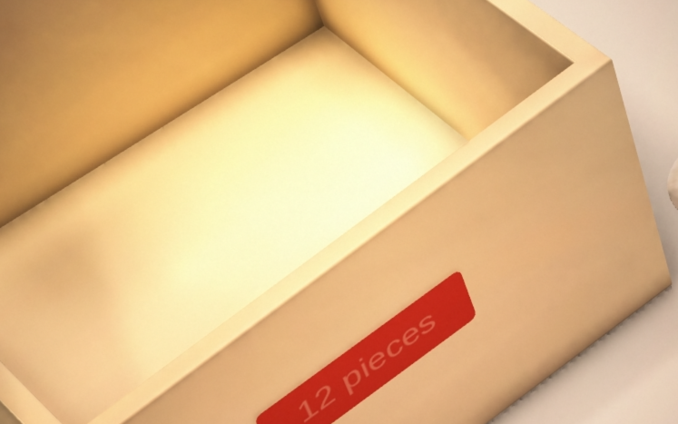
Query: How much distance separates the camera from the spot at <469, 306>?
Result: 20.2 inches
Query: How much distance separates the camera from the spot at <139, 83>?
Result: 23.9 inches
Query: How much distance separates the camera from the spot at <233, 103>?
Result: 24.2 inches
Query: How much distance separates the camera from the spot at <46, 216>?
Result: 23.9 inches
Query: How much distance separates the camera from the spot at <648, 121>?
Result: 22.9 inches
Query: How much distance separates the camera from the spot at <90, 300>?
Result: 23.0 inches
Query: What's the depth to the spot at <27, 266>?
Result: 23.5 inches
